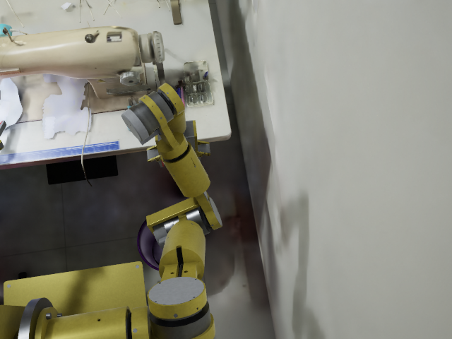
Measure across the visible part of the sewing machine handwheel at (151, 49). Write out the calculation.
Actual size ≈ 6.6 cm
Endpoints: (149, 34), (153, 60)
Apparent size = √((153 − 149)² + (60 − 34)²) = 26 px
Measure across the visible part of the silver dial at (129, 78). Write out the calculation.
Actual size ≈ 5.2 cm
Endpoints: (120, 79), (139, 77)
Apparent size = √((139 − 120)² + (79 − 77)²) = 19 px
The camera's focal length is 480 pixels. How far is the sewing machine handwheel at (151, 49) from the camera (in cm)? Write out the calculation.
Depth = focal length × actual size / apparent size = 480 × 6.6 / 26 = 121.8 cm
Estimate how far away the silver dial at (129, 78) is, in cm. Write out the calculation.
Depth = focal length × actual size / apparent size = 480 × 5.2 / 19 = 131.4 cm
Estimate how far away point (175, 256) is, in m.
0.85
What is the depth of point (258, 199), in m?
1.93
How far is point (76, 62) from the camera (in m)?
1.20
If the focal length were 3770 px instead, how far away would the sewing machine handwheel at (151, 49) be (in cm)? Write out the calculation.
Depth = focal length × actual size / apparent size = 3770 × 6.6 / 26 = 957.0 cm
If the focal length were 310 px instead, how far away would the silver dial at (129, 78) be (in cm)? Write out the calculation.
Depth = focal length × actual size / apparent size = 310 × 5.2 / 19 = 84.8 cm
